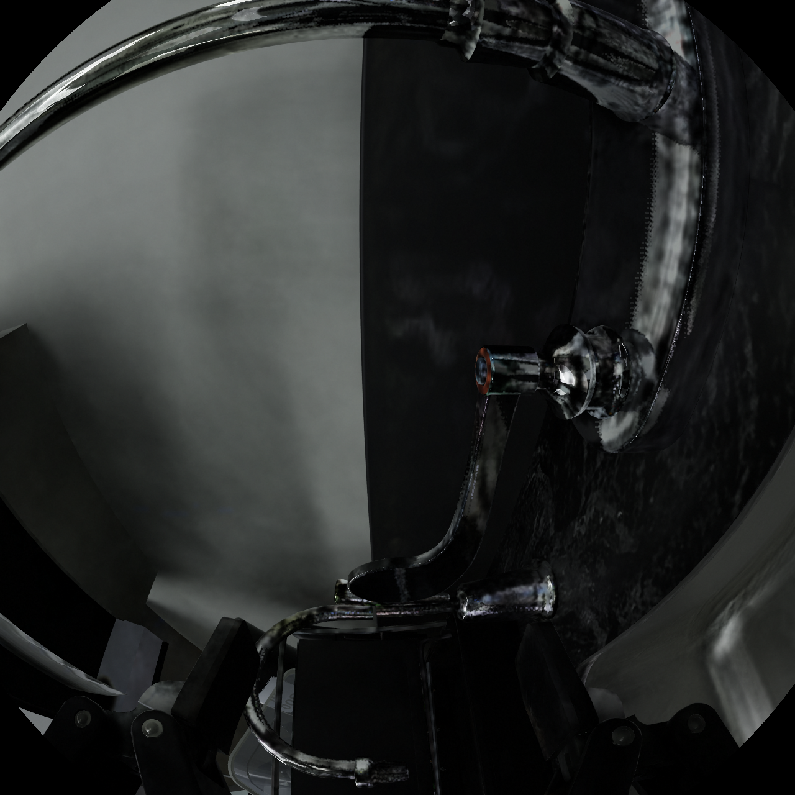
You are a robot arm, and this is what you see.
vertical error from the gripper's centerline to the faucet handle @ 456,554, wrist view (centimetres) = up by 0.6
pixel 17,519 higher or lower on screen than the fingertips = higher
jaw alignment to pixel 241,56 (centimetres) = left by 7.0, up by 22.6
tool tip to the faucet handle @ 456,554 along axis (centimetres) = 3.1
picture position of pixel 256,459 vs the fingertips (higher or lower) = higher
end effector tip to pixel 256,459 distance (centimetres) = 14.9
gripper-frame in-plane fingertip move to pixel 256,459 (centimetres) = left by 8.8, up by 1.0
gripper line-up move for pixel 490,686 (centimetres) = right by 6.2, down by 12.1
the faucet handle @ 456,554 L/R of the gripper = right
